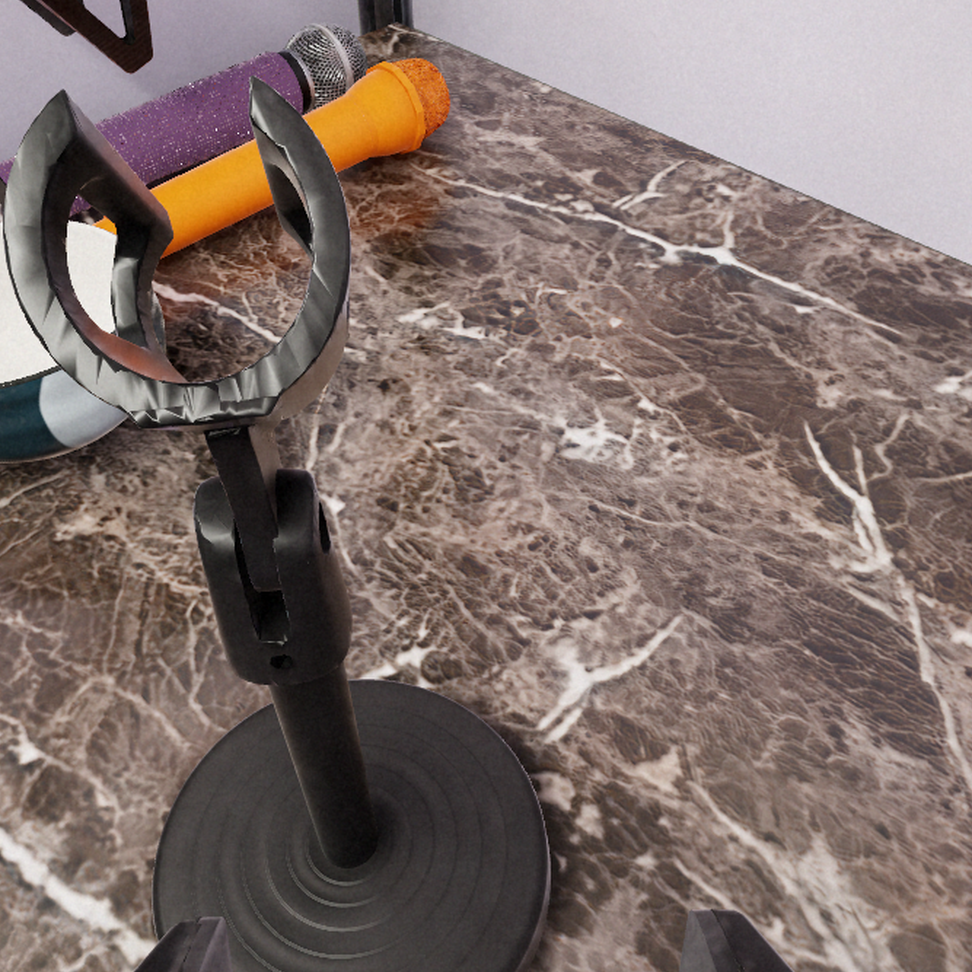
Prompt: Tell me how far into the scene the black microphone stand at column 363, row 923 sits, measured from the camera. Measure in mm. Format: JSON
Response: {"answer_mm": 236}

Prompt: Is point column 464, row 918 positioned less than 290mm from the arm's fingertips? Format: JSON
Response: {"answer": true}

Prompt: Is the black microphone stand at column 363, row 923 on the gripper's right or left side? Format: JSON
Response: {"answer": "left"}

